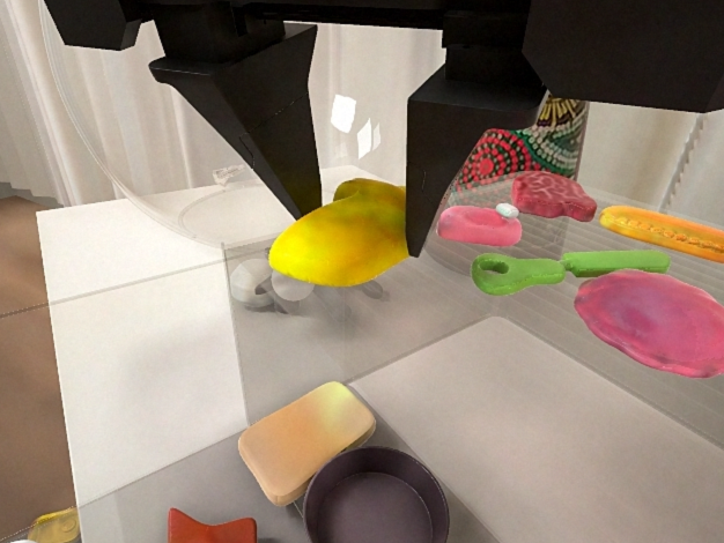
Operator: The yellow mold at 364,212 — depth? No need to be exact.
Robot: Approx. 16 cm
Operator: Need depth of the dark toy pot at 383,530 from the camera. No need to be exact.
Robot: Approx. 20 cm
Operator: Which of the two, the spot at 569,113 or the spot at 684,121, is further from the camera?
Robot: The spot at 684,121
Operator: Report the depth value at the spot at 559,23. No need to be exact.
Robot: Approx. 8 cm
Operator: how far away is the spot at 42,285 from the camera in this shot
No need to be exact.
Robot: Approx. 158 cm
